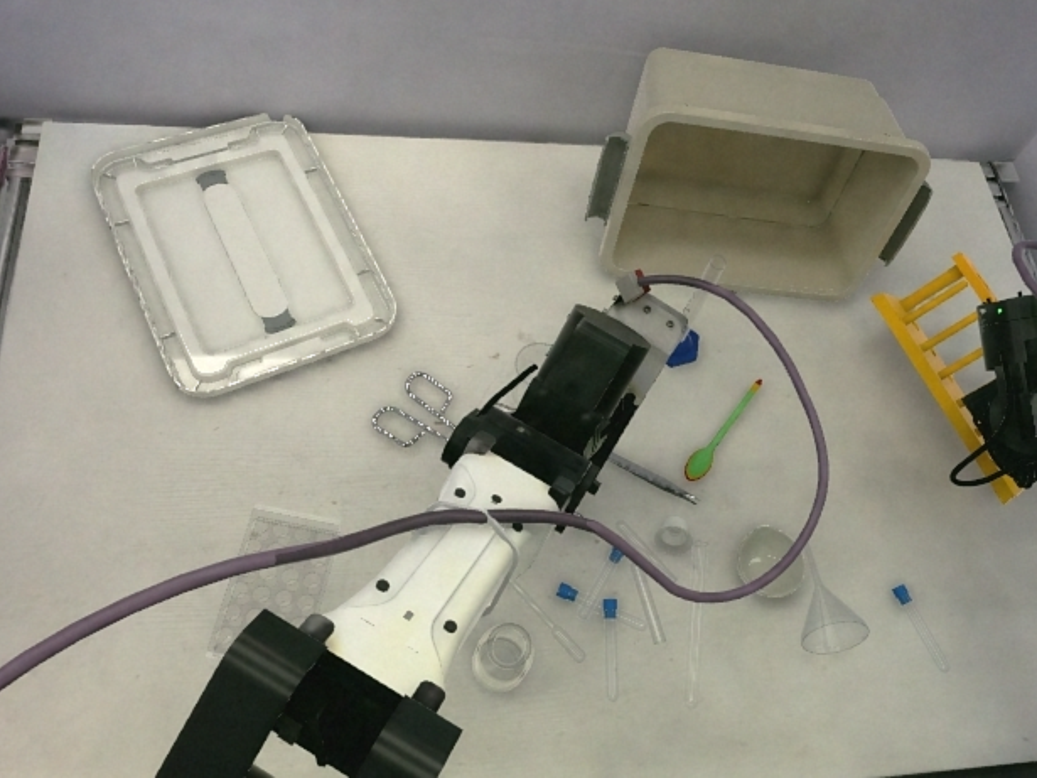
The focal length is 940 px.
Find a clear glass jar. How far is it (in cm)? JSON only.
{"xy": [501, 674], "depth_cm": 74.7}
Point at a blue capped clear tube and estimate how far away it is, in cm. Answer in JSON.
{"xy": [609, 692], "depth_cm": 80.0}
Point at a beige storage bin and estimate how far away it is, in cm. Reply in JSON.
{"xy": [734, 172], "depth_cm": 108.9}
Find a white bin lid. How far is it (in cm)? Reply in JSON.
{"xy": [258, 264], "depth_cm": 94.4}
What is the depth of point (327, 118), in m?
1.034
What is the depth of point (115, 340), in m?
0.883
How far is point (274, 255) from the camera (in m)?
0.955
